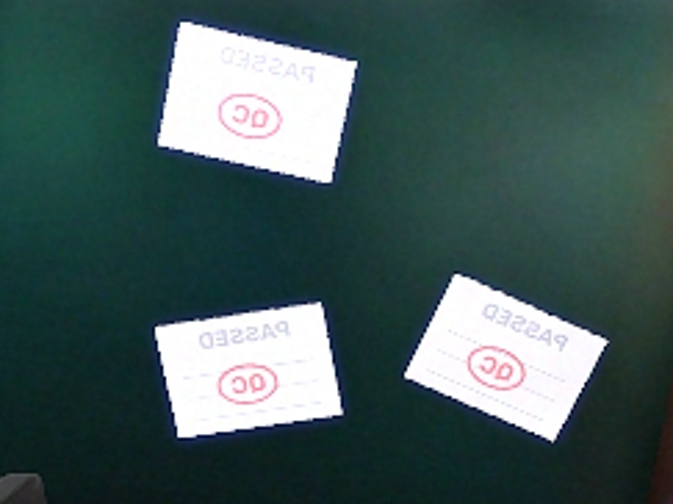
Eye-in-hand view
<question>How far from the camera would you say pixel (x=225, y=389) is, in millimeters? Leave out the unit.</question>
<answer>374</answer>
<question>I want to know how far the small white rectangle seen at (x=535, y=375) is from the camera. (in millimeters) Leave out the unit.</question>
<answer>366</answer>
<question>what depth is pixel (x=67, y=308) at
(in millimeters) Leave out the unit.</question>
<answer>372</answer>
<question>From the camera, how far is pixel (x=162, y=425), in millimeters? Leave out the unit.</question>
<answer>381</answer>
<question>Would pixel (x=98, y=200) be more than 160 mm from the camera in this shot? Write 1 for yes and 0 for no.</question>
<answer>1</answer>
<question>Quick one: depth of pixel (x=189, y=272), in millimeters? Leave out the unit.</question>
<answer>367</answer>
